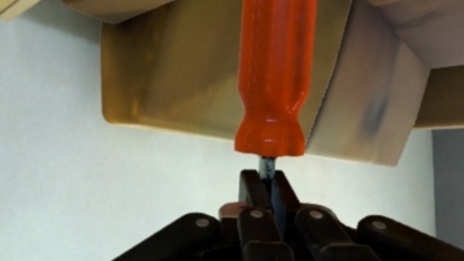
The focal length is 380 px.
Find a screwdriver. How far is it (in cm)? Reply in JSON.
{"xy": [286, 44], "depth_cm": 13.7}
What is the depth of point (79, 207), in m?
0.831
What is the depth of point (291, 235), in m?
0.133
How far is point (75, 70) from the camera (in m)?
0.841
